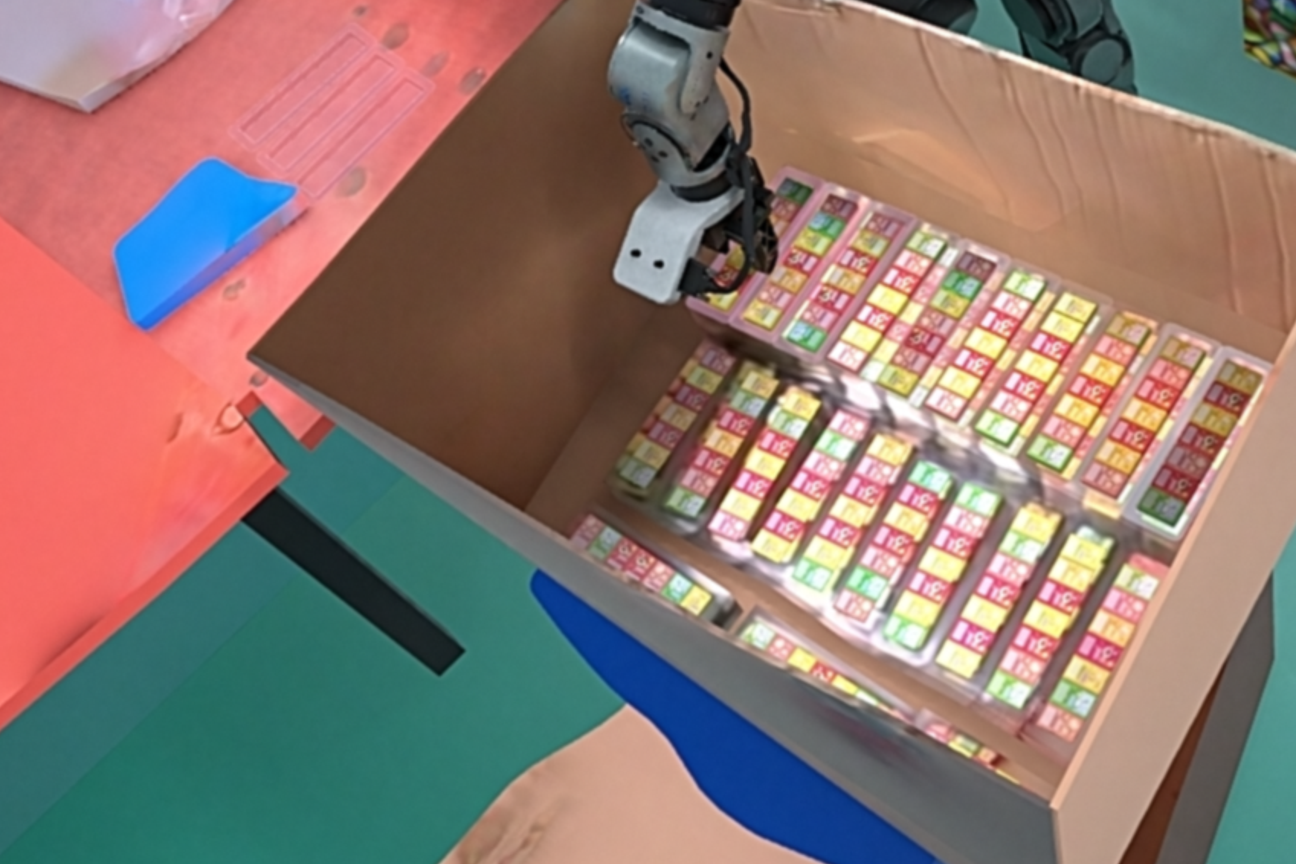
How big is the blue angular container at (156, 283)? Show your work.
Actual size ≈ 13.3 cm
Edge pixels: (122, 288), (260, 180)
Size in pixels = √((260 - 122)² + (288 - 180)²) = 175 px
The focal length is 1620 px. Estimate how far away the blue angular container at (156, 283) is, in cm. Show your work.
Distance = focal length × actual size / size in pixels = 1620 × 13.3 / 175 = 123.1 cm
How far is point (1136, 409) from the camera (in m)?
1.044
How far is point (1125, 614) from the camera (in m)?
1.018
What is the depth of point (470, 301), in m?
1.105
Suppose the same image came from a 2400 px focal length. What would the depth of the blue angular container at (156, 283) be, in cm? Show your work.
Distance = focal length × actual size / size in pixels = 2400 × 13.3 / 175 = 182.4 cm
